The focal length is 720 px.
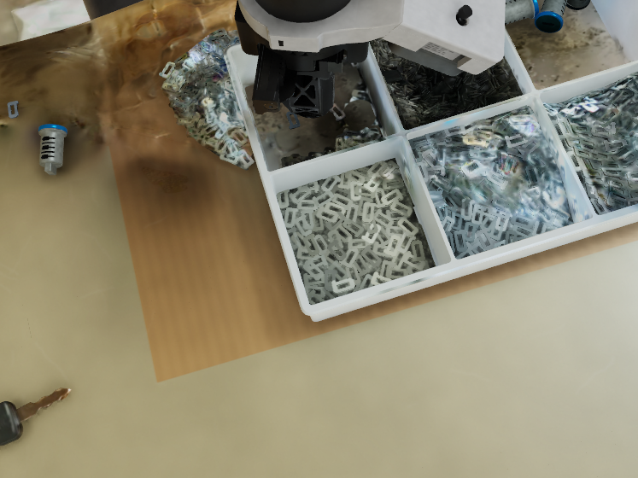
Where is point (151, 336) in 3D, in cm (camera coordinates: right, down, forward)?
(-9.3, 5.4, 39.8)

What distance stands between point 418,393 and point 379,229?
0.292 feet

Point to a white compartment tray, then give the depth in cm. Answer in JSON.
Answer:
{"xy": [595, 57], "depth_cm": 43.6}

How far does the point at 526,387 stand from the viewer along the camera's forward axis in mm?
383

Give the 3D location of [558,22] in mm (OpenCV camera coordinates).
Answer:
(144, -131, 429)

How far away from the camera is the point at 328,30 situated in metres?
0.302

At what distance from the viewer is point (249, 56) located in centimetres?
41.3

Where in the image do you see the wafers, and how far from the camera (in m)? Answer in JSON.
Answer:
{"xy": [343, 226], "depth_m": 0.394}

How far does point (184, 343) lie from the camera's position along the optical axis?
39.6 cm

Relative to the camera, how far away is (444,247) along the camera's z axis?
0.366 m

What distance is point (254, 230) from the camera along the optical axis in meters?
0.414

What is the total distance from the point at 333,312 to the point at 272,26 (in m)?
0.157

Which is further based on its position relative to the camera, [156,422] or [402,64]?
[402,64]

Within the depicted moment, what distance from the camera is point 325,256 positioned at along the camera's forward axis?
391 mm

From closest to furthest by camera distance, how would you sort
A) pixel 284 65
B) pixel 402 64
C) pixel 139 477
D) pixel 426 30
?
pixel 426 30 < pixel 284 65 < pixel 139 477 < pixel 402 64

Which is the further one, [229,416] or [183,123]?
[183,123]

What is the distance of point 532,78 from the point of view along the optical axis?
1.422ft

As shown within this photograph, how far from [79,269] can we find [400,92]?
0.694 ft

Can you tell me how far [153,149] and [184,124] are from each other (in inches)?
0.96
